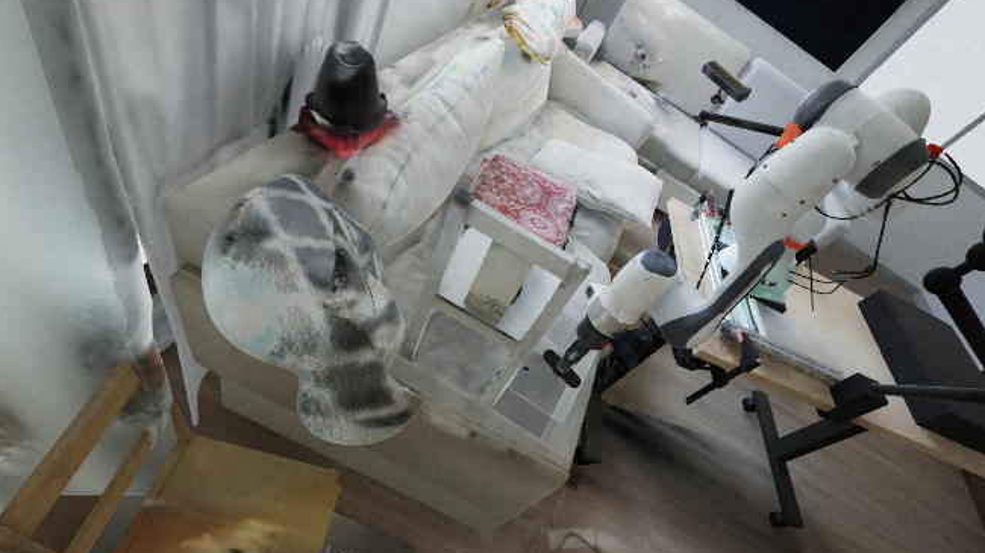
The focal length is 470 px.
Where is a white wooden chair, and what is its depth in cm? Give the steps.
Position in the image: (494, 271)
Edges: (429, 271), (542, 337)
Apparent size = sqrt((542 - 429)^2 + (337 - 271)^2) = 131 px
Real size: about 26.4 cm
Distance from the camera = focal length * real size / apparent size = 470 * 26.4 / 131 = 94.7 cm
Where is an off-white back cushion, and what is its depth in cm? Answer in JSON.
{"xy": [393, 178], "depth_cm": 95.0}
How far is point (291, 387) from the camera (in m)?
1.007
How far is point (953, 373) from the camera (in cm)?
142.3
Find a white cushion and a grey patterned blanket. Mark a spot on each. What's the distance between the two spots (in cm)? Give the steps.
White cushion: at (626, 199), depth: about 178.4 cm
Grey patterned blanket: at (243, 264), depth: about 68.9 cm
Gap in the image plane: about 94.6 cm
Depth gap = 178.4 - 68.9 = 109.5 cm
Total distance = sqrt(gap in the image plane^2 + depth gap^2) = sqrt(94.6^2 + 109.5^2) = 144.7 cm
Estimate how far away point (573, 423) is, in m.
1.237
